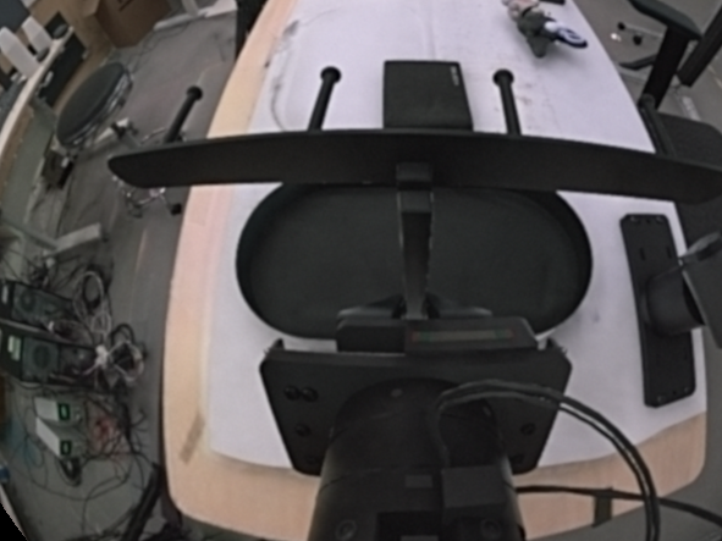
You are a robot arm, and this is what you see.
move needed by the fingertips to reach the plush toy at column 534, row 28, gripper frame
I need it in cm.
16.1 right / 25.7 up / 25.0 forward
